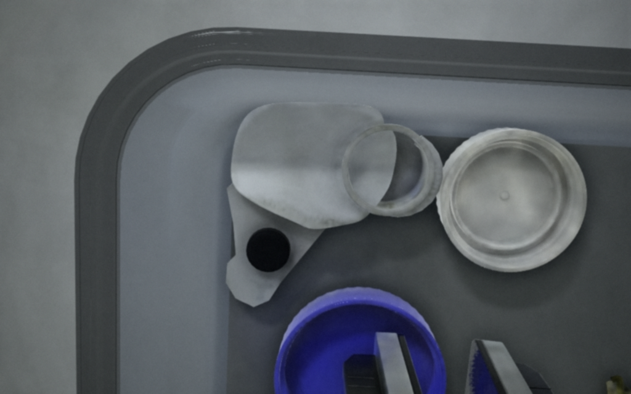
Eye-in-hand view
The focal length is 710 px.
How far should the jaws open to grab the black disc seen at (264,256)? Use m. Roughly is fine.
It's about 0.01 meters across.
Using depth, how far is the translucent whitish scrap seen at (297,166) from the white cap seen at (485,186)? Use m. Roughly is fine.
roughly 0.04 meters
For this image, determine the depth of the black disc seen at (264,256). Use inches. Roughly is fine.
That's 6 inches.
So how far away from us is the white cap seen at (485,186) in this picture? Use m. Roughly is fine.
0.16 meters, roughly.
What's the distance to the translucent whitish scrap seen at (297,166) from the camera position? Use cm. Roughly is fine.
Approximately 16 centimeters.
